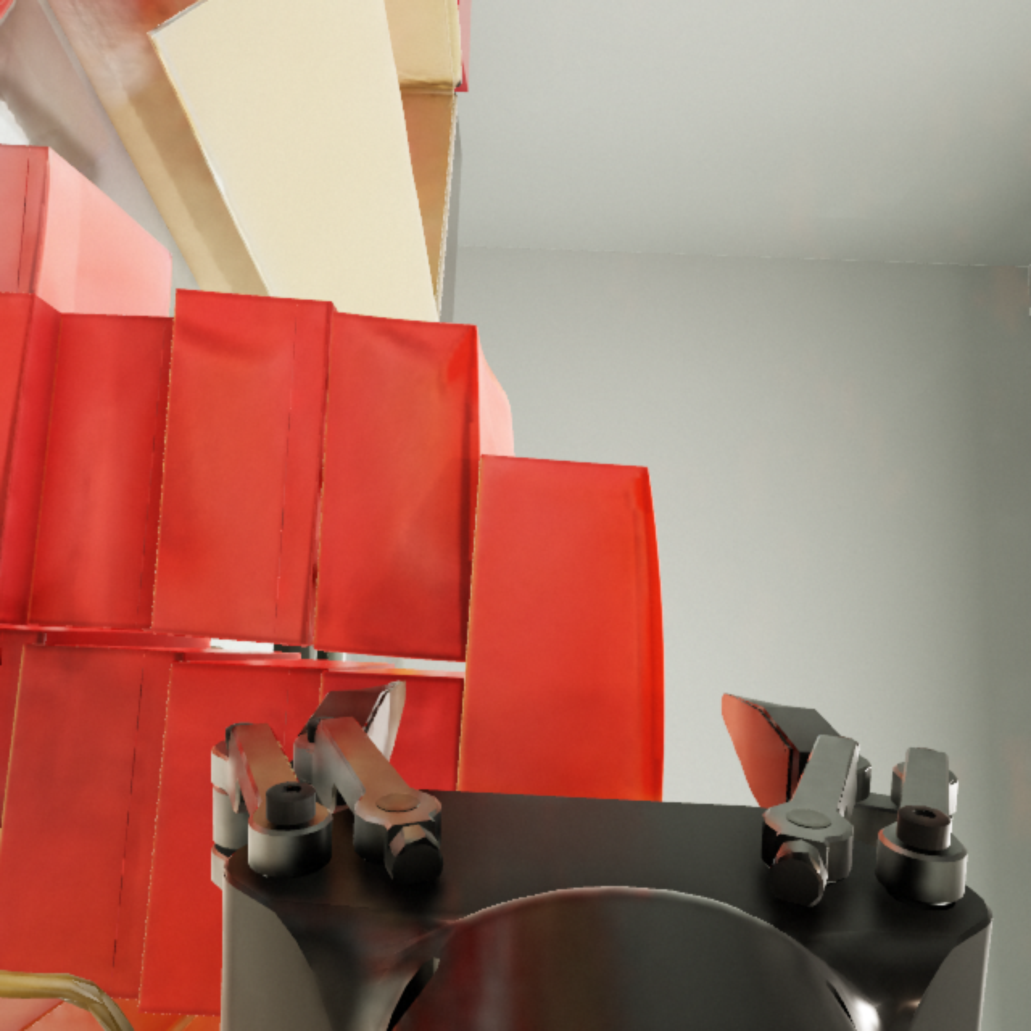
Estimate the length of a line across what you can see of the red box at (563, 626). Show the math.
Physical span ≈ 4.8 cm
Edge pixels: (468, 622), (663, 632)
Span in pixels = √((663 - 468)² + (632 - 622)²) = 195 px
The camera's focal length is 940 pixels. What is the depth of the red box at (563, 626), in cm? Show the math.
Distance from the camera = focal length × physical span / span in pixels = 940 × 4.8 / 195 = 23.1 cm
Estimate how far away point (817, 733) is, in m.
0.18
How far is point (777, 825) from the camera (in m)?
0.12
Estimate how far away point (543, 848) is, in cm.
12.2
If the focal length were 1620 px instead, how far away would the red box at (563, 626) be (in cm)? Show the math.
Distance from the camera = focal length × physical span / span in pixels = 1620 × 4.8 / 195 = 39.9 cm
